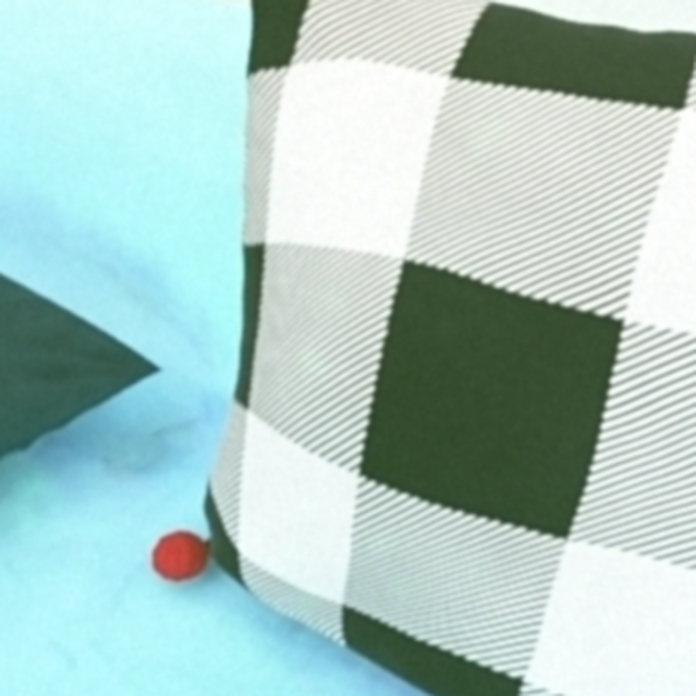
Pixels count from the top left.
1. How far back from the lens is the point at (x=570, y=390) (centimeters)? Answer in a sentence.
Along the camera's viewing axis, the point at (x=570, y=390) is 17.3 cm out.
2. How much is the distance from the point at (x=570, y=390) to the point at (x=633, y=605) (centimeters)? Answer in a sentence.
The vector from the point at (x=570, y=390) to the point at (x=633, y=605) has a length of 8.4 cm.
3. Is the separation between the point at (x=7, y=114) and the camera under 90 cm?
yes
